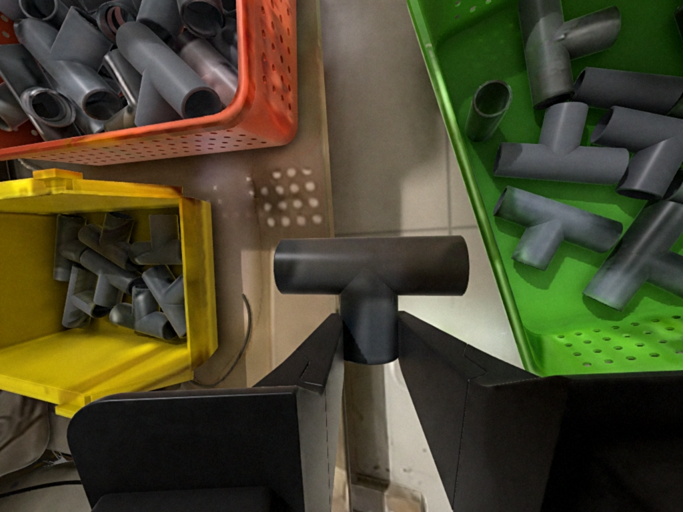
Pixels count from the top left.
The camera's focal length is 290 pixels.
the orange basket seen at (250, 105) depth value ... 14.5 cm.
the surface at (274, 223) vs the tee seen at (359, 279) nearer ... The tee seen at (359, 279).
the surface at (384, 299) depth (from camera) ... 9.6 cm.
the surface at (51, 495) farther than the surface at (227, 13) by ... 15.9 cm.
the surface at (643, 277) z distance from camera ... 19.2 cm.
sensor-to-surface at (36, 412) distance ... 33.1 cm.
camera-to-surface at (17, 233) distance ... 27.0 cm.
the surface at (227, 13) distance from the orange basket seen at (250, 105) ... 9.2 cm.
